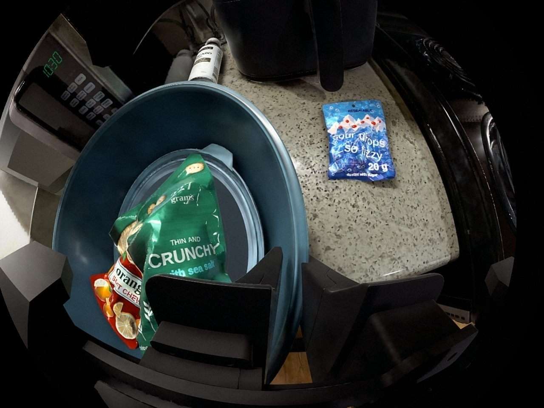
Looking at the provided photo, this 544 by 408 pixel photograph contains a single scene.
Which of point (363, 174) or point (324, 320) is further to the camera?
point (363, 174)

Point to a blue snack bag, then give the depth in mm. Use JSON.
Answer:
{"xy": [355, 134], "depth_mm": 210}

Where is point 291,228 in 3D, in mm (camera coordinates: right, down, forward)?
(10, 12, 99)

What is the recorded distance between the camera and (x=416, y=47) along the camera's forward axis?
20.4cm

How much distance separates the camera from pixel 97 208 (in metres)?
0.19

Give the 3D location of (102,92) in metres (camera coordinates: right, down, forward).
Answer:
(-0.186, -0.123, 0.133)

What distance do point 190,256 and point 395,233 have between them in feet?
0.69

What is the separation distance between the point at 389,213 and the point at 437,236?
7.5cm

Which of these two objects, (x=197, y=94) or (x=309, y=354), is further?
(x=197, y=94)

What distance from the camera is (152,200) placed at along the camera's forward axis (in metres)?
0.18

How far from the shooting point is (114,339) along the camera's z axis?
0.13 meters

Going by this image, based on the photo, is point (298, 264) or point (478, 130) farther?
point (478, 130)

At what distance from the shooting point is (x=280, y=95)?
0.27 m

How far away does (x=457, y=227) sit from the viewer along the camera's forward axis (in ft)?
0.57

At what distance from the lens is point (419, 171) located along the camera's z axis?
20.3 cm

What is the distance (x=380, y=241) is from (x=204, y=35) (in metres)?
0.60

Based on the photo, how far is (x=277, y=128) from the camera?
255 mm

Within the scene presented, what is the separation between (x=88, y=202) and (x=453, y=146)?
476 mm

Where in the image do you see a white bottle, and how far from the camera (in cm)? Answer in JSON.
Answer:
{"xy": [206, 67], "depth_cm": 26.5}
